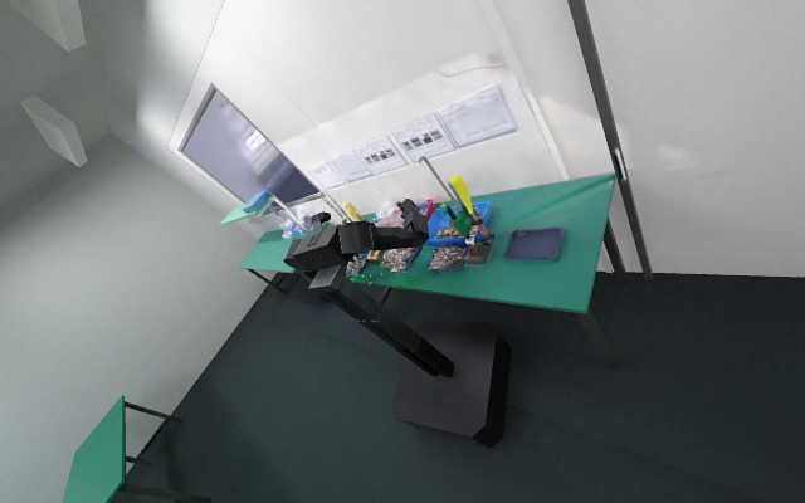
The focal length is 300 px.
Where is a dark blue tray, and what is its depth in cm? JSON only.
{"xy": [526, 239], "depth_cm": 129.4}
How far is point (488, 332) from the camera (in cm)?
171.2
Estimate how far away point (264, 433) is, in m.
2.720
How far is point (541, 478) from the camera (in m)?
1.360
